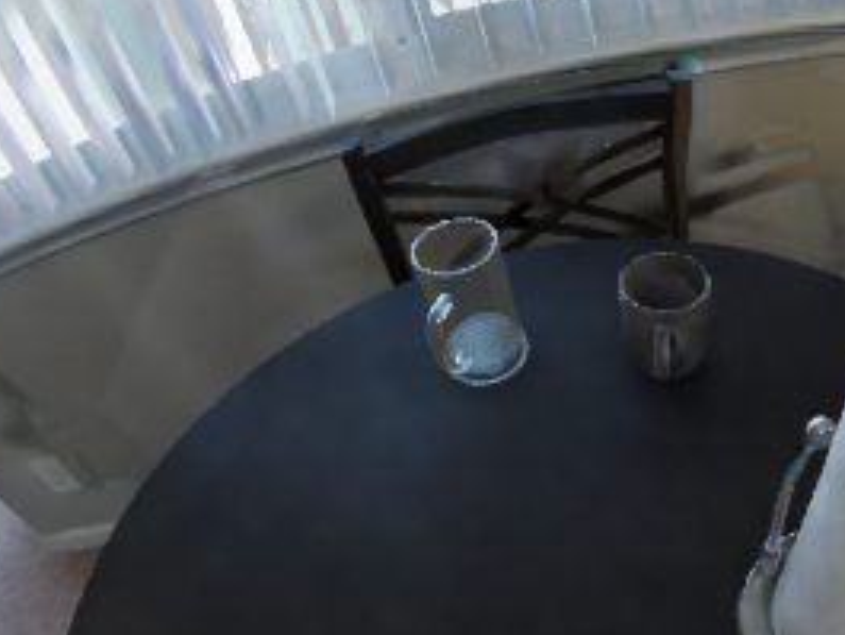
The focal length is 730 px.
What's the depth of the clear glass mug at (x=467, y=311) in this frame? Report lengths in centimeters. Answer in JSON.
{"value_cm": 70.1}

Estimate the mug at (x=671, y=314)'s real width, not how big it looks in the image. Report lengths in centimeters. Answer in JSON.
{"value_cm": 8.2}

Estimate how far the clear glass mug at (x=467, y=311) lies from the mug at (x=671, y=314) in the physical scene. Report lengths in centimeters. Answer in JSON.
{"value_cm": 19.4}

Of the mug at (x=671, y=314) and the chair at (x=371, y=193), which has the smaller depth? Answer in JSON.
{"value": "mug"}

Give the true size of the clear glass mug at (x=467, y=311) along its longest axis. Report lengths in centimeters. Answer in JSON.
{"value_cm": 17.3}

